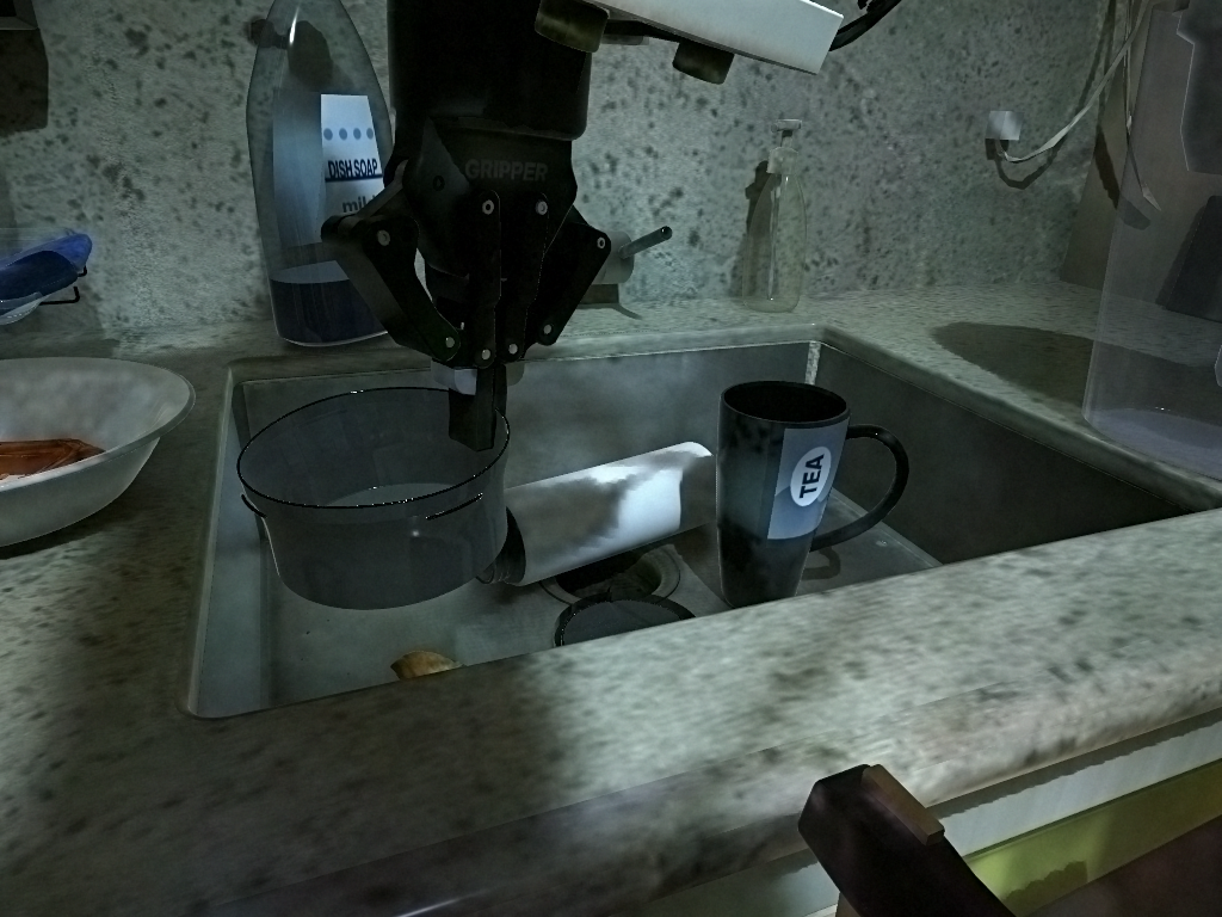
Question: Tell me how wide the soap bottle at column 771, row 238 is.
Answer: 0.058m

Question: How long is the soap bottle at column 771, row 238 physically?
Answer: 0.129m

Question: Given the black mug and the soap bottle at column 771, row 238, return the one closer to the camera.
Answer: the black mug

